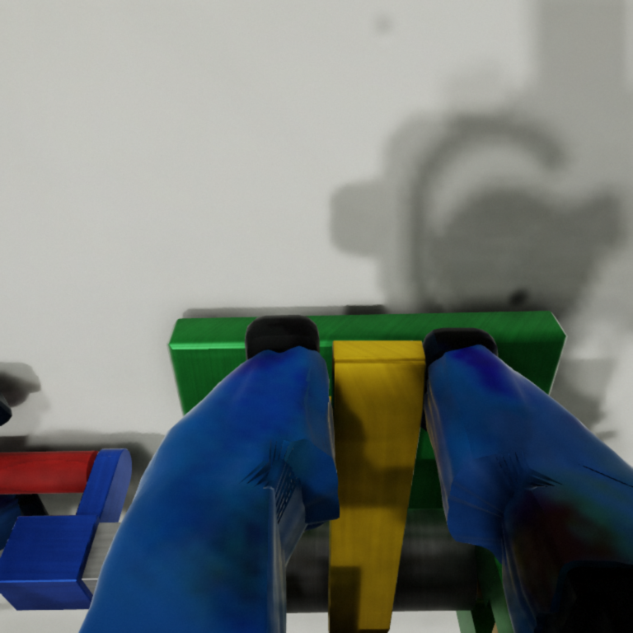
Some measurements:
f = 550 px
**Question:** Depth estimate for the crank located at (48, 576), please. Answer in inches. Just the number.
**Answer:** 5.1

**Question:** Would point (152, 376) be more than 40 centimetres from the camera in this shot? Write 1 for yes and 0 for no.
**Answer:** 0

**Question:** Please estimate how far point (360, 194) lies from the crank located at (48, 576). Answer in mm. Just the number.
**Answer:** 116

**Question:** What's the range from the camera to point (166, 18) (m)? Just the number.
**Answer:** 0.103

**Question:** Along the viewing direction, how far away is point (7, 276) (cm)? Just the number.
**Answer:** 13.5

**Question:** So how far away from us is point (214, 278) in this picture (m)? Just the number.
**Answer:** 0.135

